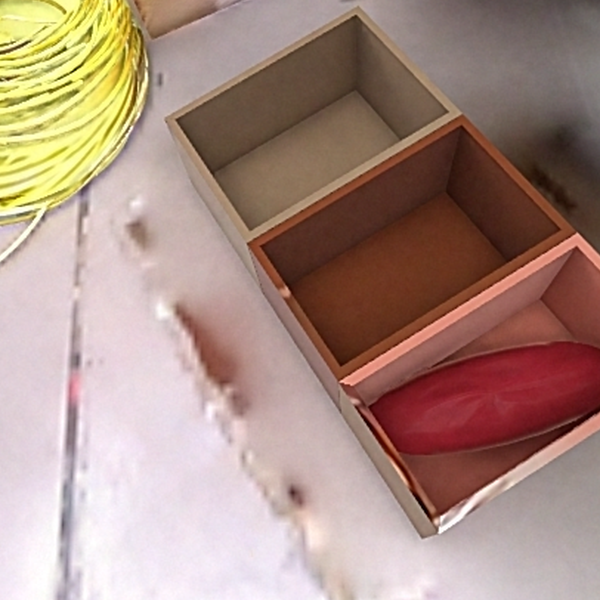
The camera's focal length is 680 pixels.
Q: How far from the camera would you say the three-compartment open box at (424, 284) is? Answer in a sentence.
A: As far as I can tell, the three-compartment open box at (424, 284) is 52.3 cm from the camera.
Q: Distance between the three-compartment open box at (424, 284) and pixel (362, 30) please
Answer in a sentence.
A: The vector from the three-compartment open box at (424, 284) to pixel (362, 30) has a length of 19.6 cm.
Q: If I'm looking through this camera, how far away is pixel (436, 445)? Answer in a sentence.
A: Measured from the camera, pixel (436, 445) is 45.3 cm away.
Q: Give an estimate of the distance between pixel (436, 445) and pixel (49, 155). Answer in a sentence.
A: The estimated distance from pixel (49, 155) to pixel (436, 445) is 38.3 cm.
